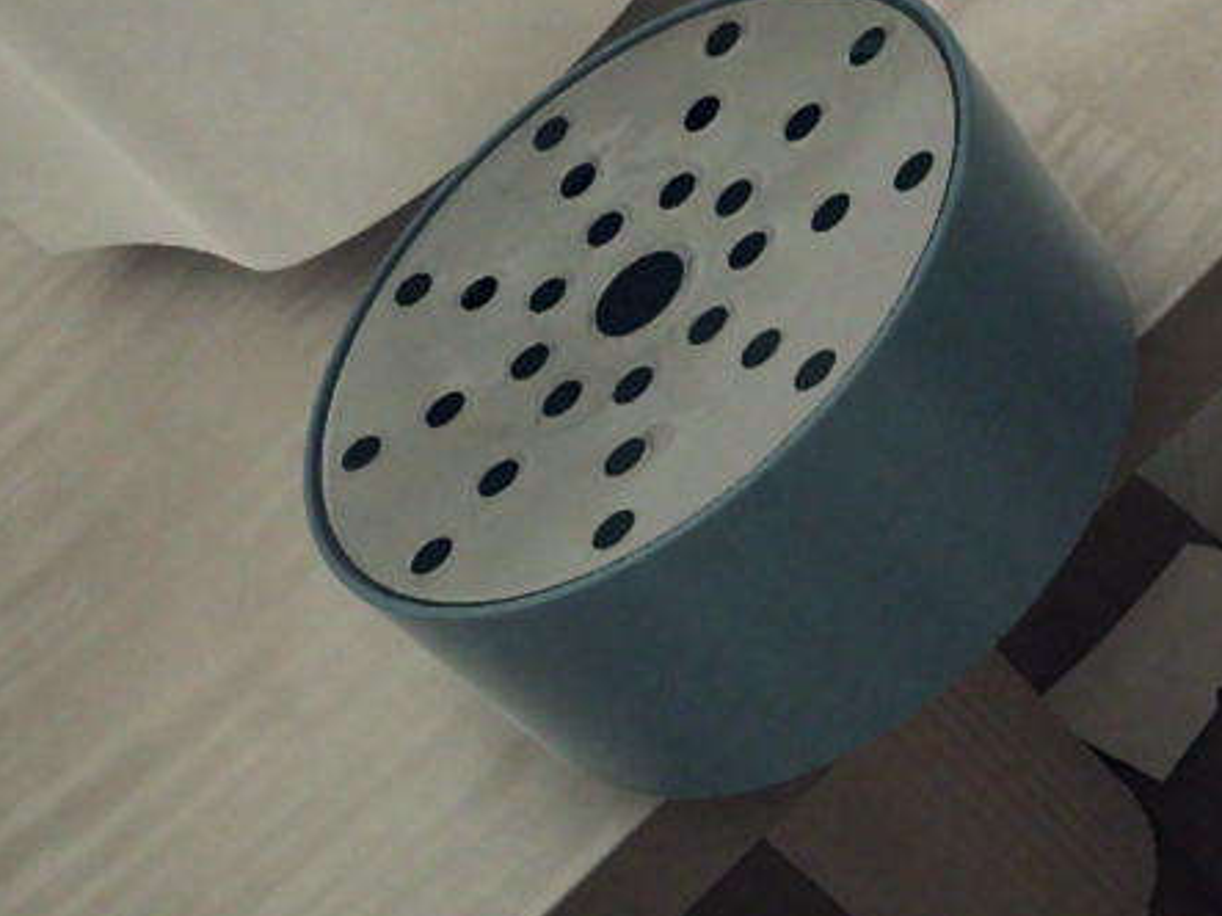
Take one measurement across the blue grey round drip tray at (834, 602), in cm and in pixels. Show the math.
Real size ≈ 10.7 cm
Edge pixels: (456, 675), (1014, 117)
Apparent size = √((1014 - 456)² + (675 - 117)²) = 789 px
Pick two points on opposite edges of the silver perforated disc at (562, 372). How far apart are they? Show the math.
Real size ≈ 11.1 cm
Edge pixels: (364, 571), (912, 22)
Apparent size = √((912 - 364)² + (571 - 22)²) = 776 px
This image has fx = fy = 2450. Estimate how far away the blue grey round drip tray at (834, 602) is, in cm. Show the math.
Distance = focal length · real size / apparent size = 2450 · 10.7 / 789 = 33.2 cm
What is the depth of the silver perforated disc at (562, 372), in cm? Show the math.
Distance = focal length · real size / apparent size = 2450 · 11.1 / 776 = 35.0 cm
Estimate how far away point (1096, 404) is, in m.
0.341
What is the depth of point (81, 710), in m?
0.461
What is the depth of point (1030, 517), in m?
0.332
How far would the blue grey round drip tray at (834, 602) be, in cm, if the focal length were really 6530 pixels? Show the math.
Distance = focal length · real size / apparent size = 6530 · 10.7 / 789 = 88.6 cm
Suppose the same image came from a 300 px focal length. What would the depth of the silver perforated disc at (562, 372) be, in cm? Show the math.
Distance = focal length · real size / apparent size = 300 · 11.1 / 776 = 4.3 cm
